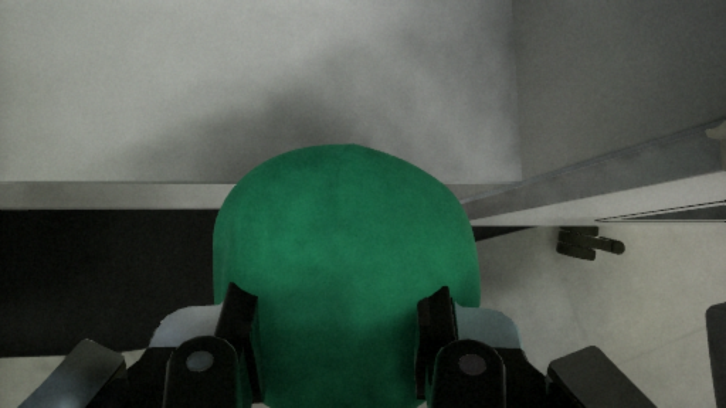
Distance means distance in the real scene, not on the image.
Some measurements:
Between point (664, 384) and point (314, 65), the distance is 89.7 cm.
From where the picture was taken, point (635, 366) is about 89.9 cm away.
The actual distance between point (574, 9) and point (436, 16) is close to 5.5 cm.
